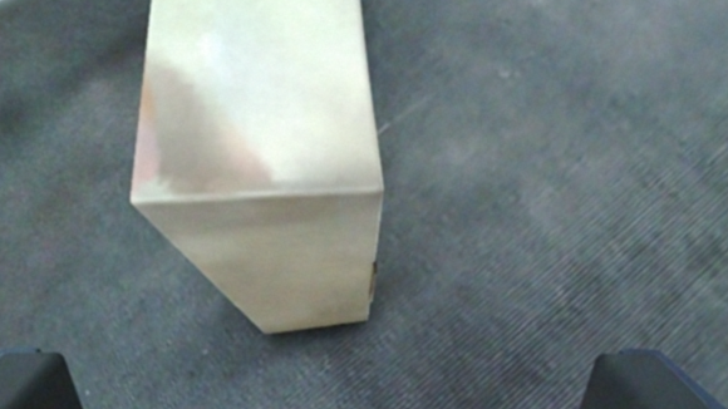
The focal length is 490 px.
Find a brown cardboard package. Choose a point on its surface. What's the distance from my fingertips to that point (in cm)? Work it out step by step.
Where the fingertips would meet: pixel (330, 394), depth: about 8.6 cm
Brown cardboard package: pixel (247, 192), depth: about 10.7 cm
Forward = object depth - fingertip depth = 10.7 - 8.6 = 2.1 cm
Right of the fingertips: about -1.8 cm
Down from the fingertips: about -3.9 cm
Straight-line distance = sqrt(forward^2 + right^2 + down^2) = sqrt(2.1^2 + (-1.8)^2 + (-3.9)^2) = 4.8 cm
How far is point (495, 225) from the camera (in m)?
0.27
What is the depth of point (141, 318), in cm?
25.1
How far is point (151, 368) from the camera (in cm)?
24.4
